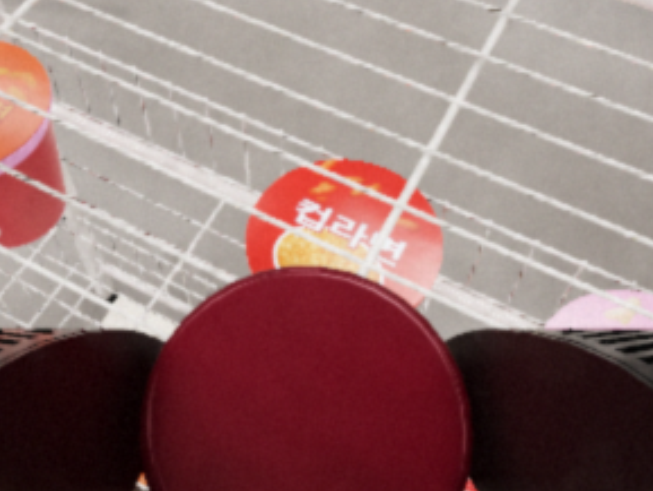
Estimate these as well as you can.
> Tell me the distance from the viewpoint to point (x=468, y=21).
1106 mm.
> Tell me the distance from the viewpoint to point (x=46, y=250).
906 mm.
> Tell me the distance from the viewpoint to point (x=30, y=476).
64 mm.
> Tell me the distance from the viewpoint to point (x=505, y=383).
82 mm.
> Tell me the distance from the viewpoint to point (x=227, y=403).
86 mm.
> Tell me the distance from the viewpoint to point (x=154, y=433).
85 mm.
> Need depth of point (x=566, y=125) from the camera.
1019 mm.
